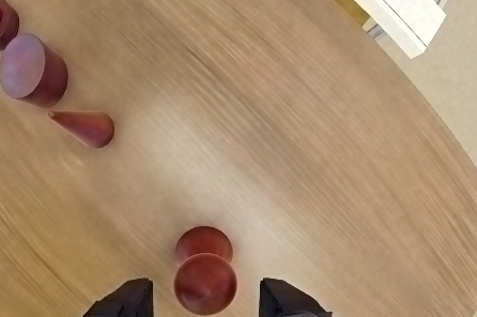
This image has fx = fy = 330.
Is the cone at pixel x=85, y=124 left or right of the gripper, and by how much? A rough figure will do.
My estimate is 7 centimeters to the left.

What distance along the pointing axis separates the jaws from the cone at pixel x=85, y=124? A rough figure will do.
About 2 centimeters, forward only.

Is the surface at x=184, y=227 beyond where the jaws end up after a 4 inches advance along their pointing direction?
No

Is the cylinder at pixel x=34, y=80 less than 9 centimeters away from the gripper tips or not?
No

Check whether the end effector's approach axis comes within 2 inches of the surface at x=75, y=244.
No

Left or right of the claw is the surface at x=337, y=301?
For the surface at x=337, y=301, it's right.

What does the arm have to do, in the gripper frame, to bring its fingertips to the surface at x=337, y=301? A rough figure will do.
You'd move 10 centimeters to the right, 4 centimeters down and 7 centimeters forward.

